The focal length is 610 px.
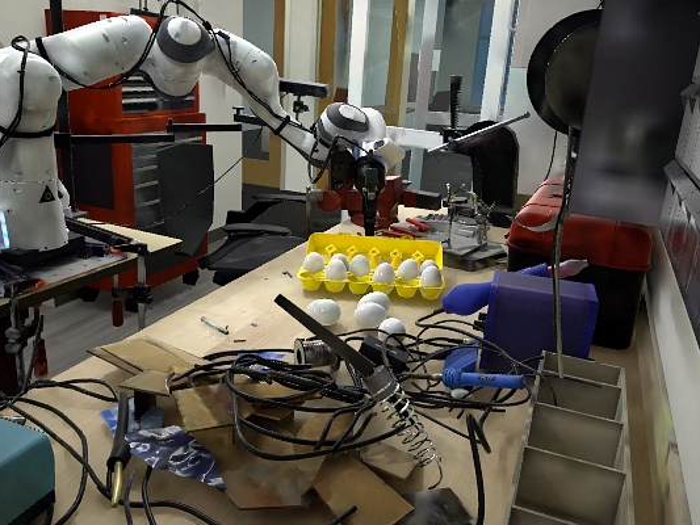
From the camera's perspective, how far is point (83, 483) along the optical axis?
629mm

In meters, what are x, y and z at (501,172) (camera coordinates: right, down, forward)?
(0.440, -0.262, 1.761)

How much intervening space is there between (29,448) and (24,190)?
2.629ft

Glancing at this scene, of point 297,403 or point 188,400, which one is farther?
point 297,403

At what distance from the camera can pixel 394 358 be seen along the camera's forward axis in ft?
2.848

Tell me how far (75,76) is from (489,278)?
0.970 m

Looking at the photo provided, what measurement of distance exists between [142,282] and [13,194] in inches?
12.81

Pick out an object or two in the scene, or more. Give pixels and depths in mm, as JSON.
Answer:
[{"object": "dark grey plate", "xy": [440, 503], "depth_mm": 622}]

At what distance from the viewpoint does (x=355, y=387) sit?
0.818 metres

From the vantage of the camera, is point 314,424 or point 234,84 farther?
point 234,84

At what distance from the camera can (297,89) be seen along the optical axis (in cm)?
159.5

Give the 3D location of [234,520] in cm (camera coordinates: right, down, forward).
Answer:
(-11.4, 25.5, 59.9)

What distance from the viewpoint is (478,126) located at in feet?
5.741

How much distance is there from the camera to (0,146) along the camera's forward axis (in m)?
1.182

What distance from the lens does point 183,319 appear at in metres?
1.041

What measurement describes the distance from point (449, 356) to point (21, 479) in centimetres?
58.3

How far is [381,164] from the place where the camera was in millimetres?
1417

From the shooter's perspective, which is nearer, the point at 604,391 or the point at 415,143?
the point at 604,391
